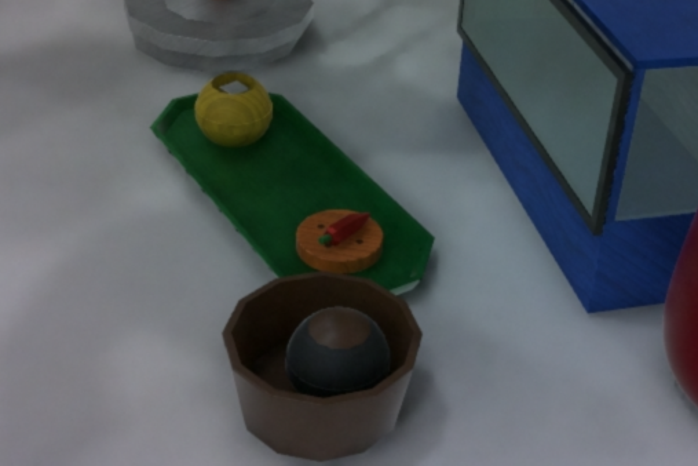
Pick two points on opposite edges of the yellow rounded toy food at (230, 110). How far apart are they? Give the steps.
Actual size ≈ 3.5 cm
Edge pixels: (195, 110), (272, 110)
Apparent size = 272 − 195 = 77 px
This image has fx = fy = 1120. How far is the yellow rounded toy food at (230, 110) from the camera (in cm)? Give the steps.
Distance from the camera = focal length × actual size ÷ apparent size = 1120 × 3.5 ÷ 77 = 50.9 cm
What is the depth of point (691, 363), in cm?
39.7
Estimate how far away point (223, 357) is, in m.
0.42
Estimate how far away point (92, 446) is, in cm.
37.5
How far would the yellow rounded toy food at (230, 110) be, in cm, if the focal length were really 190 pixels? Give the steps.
Distance from the camera = focal length × actual size ÷ apparent size = 190 × 3.5 ÷ 77 = 8.6 cm
